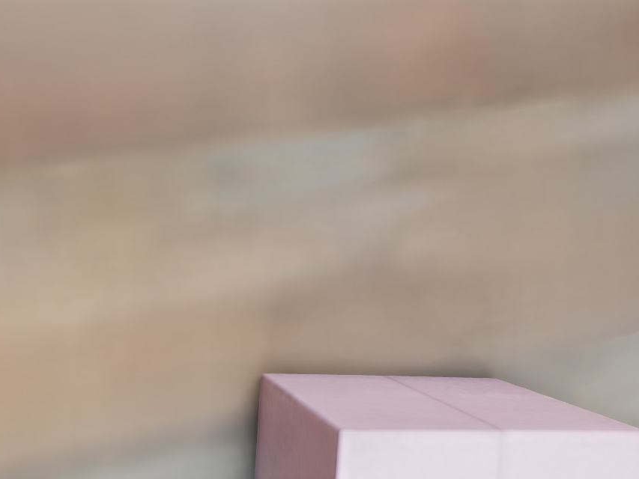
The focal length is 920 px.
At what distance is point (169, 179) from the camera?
169mm

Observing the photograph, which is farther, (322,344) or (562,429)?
(322,344)

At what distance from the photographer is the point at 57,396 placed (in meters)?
0.164

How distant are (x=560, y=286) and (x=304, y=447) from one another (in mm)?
76

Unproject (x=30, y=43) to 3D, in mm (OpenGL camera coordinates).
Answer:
(-51, 35, -162)

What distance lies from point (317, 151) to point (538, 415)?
6.5cm

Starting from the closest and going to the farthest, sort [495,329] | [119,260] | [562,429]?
[562,429] → [119,260] → [495,329]

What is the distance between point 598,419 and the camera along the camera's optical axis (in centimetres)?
14.8

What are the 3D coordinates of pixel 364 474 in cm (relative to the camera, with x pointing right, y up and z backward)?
(0.6, -3.3, -12.8)

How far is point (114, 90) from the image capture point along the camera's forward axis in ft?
0.546

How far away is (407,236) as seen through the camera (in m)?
0.183

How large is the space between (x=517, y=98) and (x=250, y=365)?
77 millimetres

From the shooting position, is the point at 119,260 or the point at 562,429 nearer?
the point at 562,429

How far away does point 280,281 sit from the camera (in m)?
0.176

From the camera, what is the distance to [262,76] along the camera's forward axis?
174 millimetres

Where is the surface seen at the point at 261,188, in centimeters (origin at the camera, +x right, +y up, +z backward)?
(-1.1, 1.0, -17.4)

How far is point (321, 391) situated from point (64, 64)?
74mm

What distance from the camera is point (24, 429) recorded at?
0.163 metres

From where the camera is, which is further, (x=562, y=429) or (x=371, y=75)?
(x=371, y=75)

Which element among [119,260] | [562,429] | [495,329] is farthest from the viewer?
[495,329]

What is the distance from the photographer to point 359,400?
151 millimetres

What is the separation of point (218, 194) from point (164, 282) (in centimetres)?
1.9

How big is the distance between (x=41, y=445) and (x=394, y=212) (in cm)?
7.9
